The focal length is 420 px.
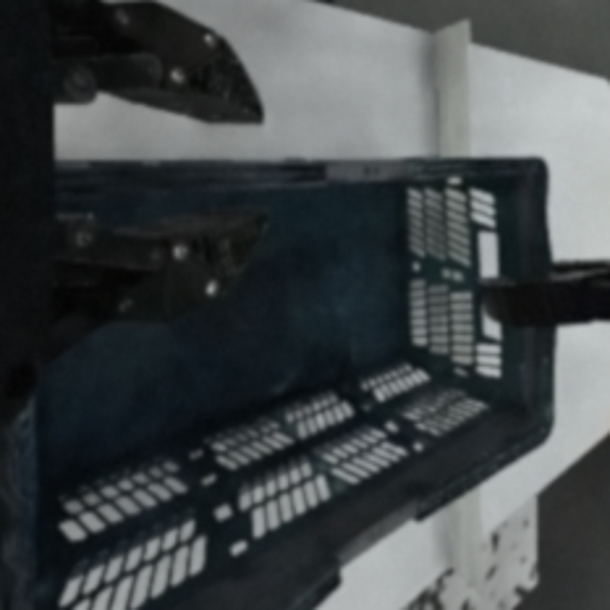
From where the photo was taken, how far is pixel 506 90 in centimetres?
43.6

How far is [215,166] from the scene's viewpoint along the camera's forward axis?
0.164m

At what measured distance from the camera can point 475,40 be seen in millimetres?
1279

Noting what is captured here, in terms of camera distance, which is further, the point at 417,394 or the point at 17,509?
the point at 417,394

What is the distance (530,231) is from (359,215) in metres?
0.158

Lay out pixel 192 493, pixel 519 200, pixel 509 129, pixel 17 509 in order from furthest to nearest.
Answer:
pixel 509 129 → pixel 192 493 → pixel 519 200 → pixel 17 509

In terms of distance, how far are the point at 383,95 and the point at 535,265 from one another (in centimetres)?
21.6

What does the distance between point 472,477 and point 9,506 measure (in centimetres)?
22.6

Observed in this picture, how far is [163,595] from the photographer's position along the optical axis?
253mm

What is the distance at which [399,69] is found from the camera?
0.363 meters

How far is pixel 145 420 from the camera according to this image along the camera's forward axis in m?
0.352

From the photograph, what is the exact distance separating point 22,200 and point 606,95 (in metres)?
0.791

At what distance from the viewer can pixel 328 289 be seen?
389 mm

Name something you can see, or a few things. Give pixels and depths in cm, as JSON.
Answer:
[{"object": "divider bar", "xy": [451, 77], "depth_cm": 36.8}]

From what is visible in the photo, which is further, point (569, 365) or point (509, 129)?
point (569, 365)

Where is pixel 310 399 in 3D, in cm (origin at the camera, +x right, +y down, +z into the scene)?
(1.7, 6.0, 38.9)

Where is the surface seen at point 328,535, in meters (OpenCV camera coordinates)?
(0.022, 0.103, 0.261)

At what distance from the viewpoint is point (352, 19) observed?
328mm
